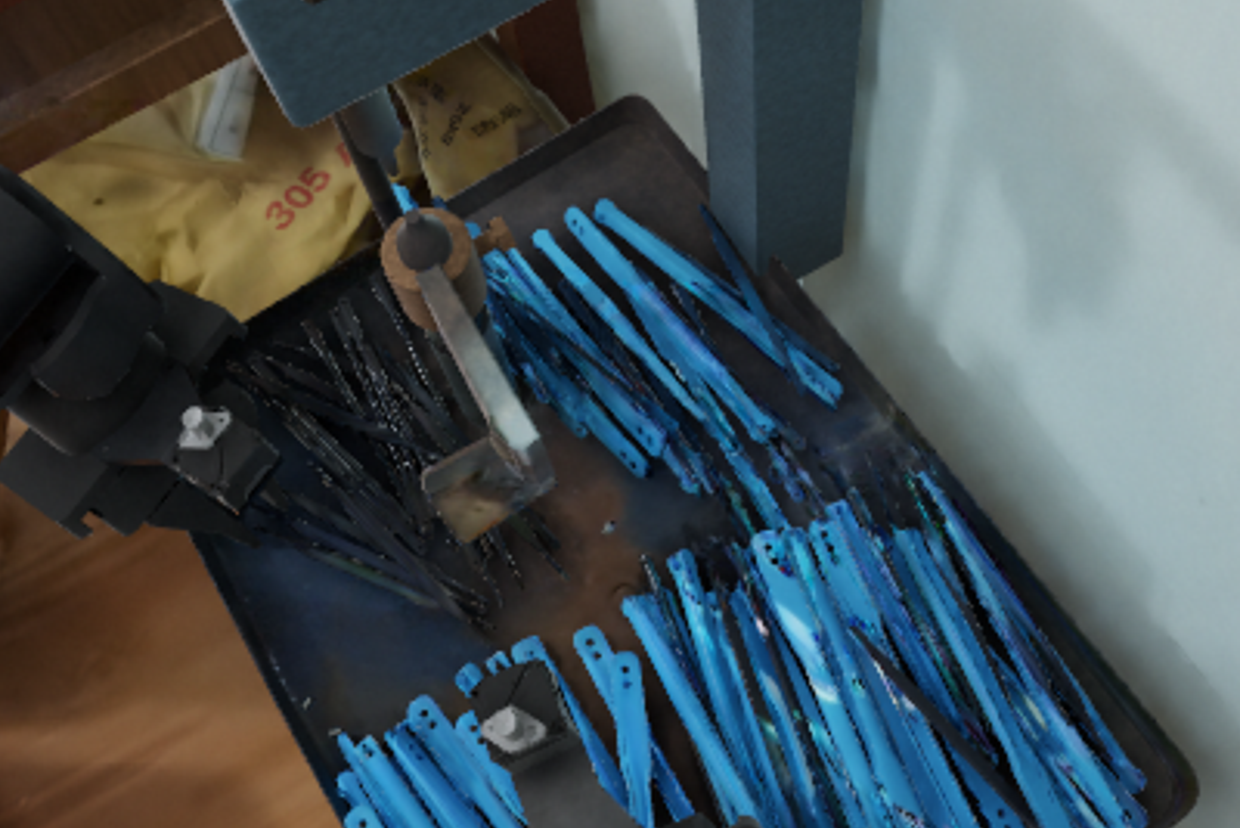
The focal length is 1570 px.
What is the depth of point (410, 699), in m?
0.649
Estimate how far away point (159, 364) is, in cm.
60.6
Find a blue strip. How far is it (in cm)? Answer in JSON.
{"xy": [900, 627], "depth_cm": 62.3}
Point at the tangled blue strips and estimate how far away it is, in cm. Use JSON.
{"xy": [739, 783], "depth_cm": 58.9}
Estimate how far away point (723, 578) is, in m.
0.656
